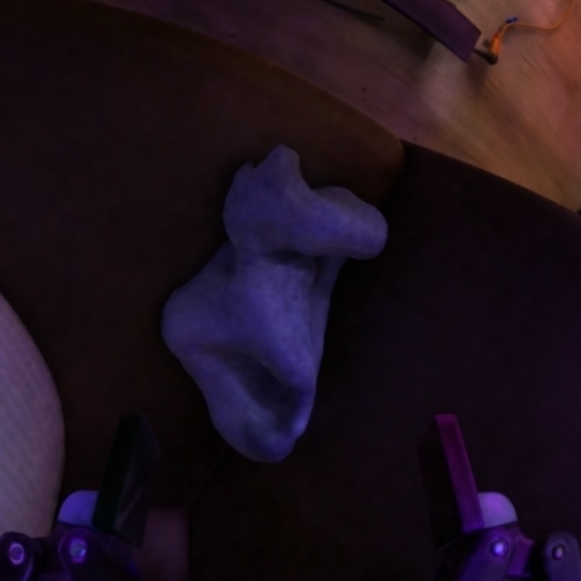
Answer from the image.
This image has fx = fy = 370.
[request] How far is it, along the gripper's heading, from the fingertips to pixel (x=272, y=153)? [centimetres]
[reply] 10.1 cm more.
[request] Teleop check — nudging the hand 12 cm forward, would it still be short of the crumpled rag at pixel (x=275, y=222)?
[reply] no
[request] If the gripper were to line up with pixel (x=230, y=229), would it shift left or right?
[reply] It's left for pixel (x=230, y=229).
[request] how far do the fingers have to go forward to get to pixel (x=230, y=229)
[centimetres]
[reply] Roughly 9.4 cm.
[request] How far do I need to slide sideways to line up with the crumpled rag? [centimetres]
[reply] It's 0.5 cm to the left.
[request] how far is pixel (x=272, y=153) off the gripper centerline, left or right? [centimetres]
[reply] 0.7 cm to the left, more or less.
